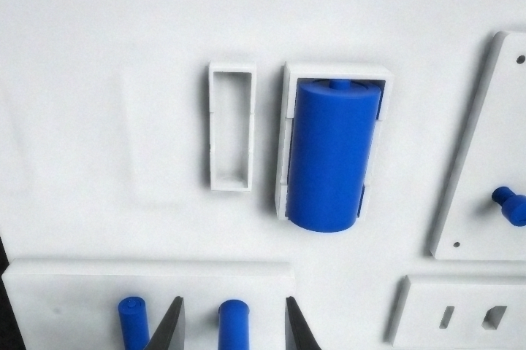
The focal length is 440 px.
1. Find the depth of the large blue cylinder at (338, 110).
0.162 m
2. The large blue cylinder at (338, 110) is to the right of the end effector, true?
yes
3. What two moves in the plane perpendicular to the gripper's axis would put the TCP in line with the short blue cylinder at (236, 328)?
left 0.001 m and down 0.042 m
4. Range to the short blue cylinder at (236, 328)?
0.219 m
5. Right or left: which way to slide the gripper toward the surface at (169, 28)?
left
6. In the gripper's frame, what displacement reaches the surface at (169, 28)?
left 0.026 m, up 0.093 m and forward 0.062 m
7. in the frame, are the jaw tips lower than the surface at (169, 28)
yes
